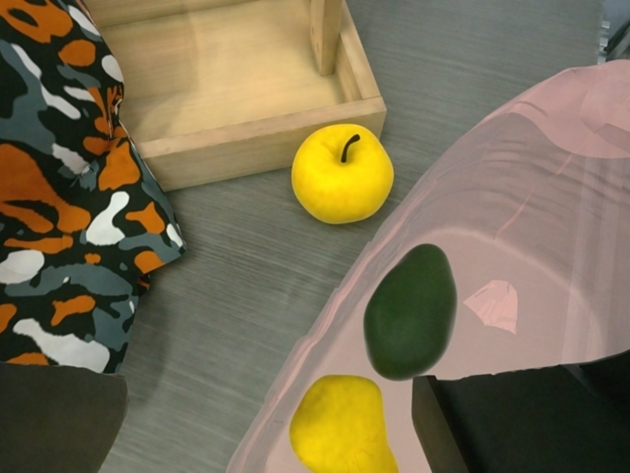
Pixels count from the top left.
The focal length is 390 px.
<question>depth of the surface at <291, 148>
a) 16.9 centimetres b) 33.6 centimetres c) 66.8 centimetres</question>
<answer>b</answer>
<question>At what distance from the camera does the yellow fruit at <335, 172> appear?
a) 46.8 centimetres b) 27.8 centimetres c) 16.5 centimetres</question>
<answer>b</answer>
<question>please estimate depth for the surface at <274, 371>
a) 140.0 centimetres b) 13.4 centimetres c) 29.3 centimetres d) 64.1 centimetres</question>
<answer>c</answer>
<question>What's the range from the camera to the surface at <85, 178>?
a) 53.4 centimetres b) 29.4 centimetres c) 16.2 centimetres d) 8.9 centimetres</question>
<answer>b</answer>
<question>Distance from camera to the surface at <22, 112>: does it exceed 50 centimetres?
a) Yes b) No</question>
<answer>b</answer>
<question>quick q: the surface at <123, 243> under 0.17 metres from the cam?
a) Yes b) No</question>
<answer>b</answer>
